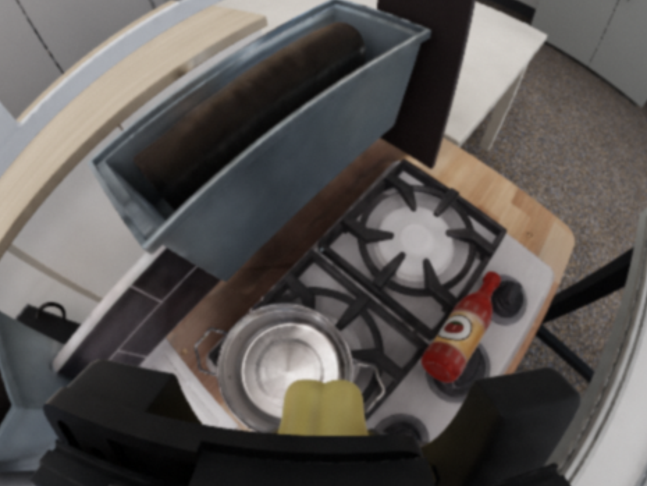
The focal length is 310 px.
Next: point [249, 284] or the stove knob at pixel [501, 297], which is closer to the camera?
The stove knob at pixel [501, 297] is closest.
Is the silver metal pot at pixel [258, 396] or point [572, 91] the nearer one?
The silver metal pot at pixel [258, 396] is closer.
How far into the scene is the blue-grey bin at pixel [327, 134], counting from the camera in inches?
Maybe 8.3 inches.
Between the stove knob at pixel [501, 297] and the silver metal pot at pixel [258, 396], how far is it in inches?
The distance is about 8.7 inches.
How long would a straight line from the blue-grey bin at pixel [327, 134] to point [162, 152] be in inches?
Somewhere around 4.5 inches.
In this image, which is closer: point [477, 139] or point [569, 82]?
Point [477, 139] sits closer.
